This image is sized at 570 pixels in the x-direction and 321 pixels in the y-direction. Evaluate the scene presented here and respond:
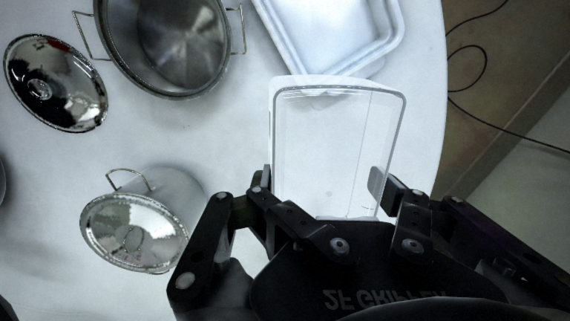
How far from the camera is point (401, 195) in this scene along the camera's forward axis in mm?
125

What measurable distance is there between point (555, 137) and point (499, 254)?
1254mm

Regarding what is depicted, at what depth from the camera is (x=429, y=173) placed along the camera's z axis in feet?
0.813

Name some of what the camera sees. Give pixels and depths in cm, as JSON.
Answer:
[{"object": "silver pot", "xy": [166, 40], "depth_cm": 18.5}, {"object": "silver lid", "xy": [148, 243], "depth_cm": 19.5}]

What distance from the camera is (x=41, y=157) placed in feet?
0.756

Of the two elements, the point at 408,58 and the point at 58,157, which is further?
the point at 58,157

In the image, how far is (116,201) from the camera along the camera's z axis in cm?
17.8

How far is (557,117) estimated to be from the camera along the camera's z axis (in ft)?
2.706

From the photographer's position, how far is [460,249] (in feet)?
0.326

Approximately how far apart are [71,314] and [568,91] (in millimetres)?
1707

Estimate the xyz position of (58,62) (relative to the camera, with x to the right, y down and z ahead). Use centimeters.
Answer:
(-21.1, -9.1, 18.5)

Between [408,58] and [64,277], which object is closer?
[408,58]

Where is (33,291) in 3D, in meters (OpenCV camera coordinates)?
(-0.410, 0.213, 0.324)

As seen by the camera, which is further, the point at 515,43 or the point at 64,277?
the point at 515,43

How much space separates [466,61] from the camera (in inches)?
34.02

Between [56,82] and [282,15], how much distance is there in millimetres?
223

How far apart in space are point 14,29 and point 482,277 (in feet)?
1.210

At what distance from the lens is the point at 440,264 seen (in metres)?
0.074
